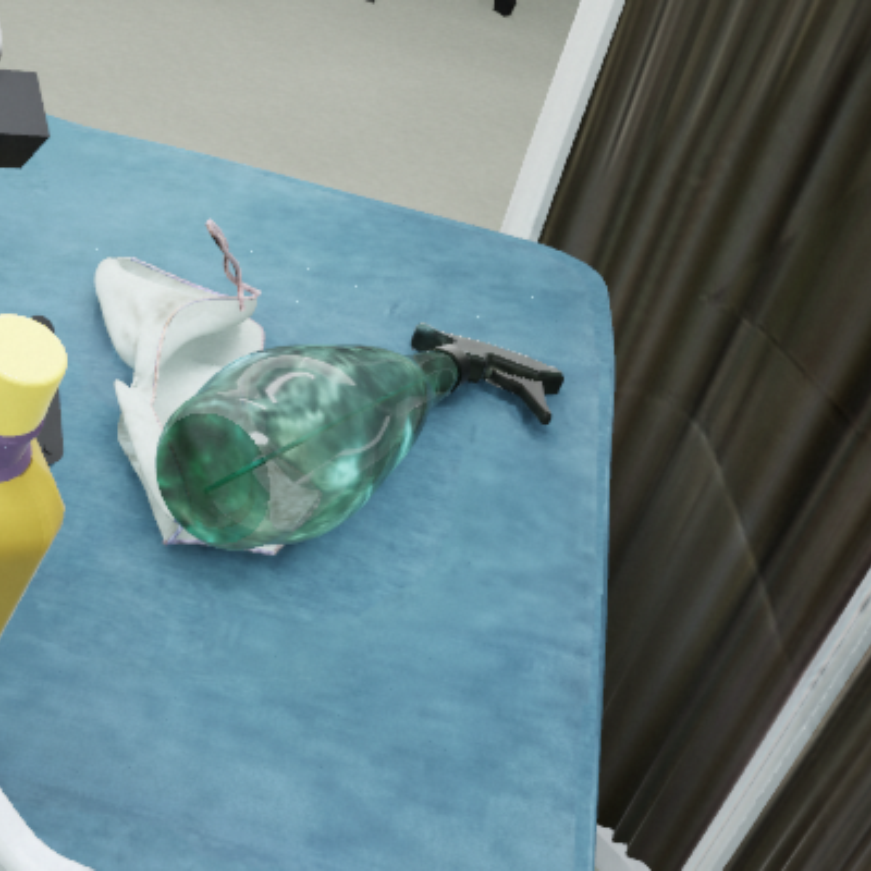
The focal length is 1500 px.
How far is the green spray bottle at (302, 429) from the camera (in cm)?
72.6
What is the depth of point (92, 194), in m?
1.047
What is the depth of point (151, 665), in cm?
67.9
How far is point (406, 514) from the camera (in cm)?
80.6
